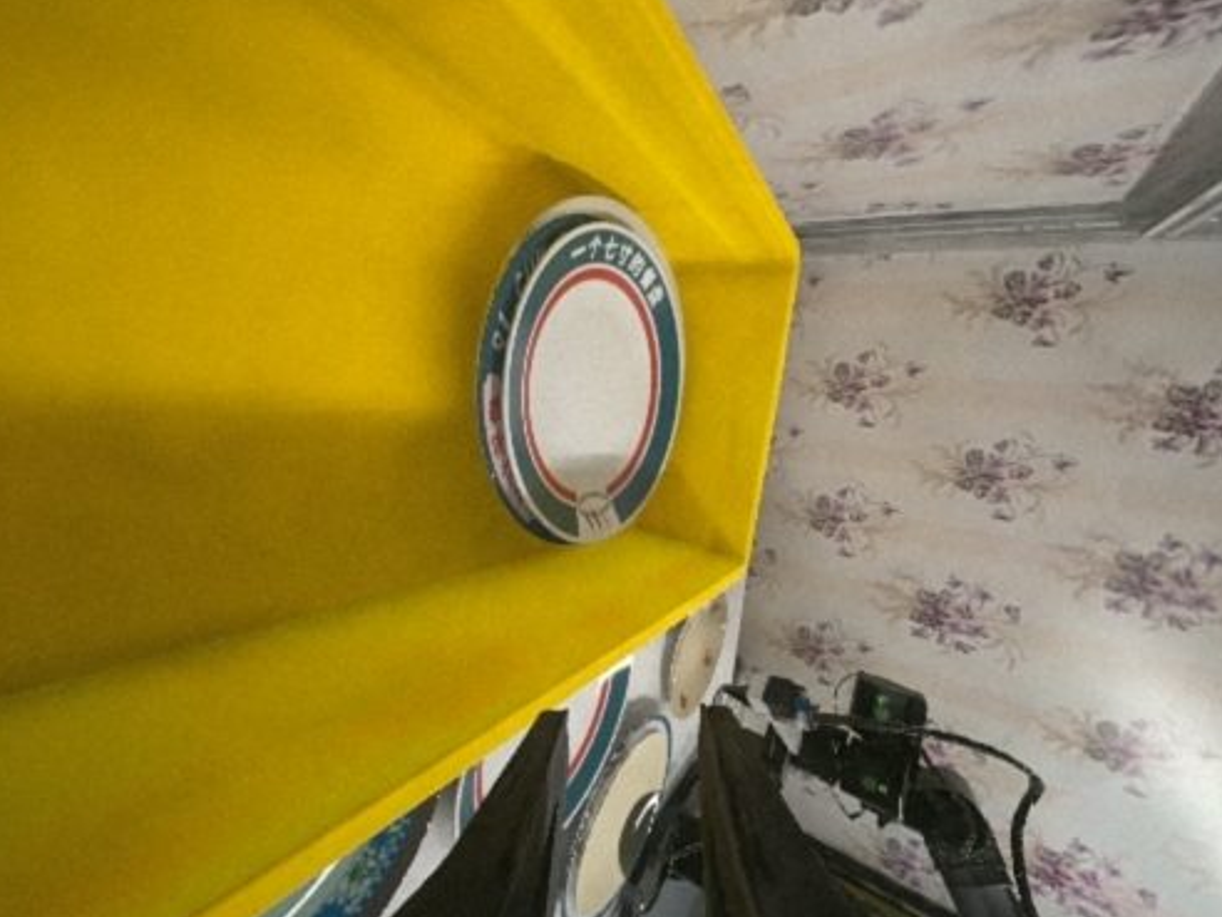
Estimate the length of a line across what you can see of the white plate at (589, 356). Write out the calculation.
Actual size ≈ 17.7 cm
Edges: (592, 224), (592, 543)
Apparent size = 543 - 224 = 319 px
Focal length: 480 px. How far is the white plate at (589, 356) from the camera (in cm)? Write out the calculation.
Distance from the camera = focal length * actual size / apparent size = 480 * 17.7 / 319 = 26.6 cm
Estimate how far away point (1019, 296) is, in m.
0.605
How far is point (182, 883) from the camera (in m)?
0.090
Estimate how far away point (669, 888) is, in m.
0.673
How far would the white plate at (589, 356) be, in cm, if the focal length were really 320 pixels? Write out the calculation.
Distance from the camera = focal length * actual size / apparent size = 320 * 17.7 / 319 = 17.8 cm
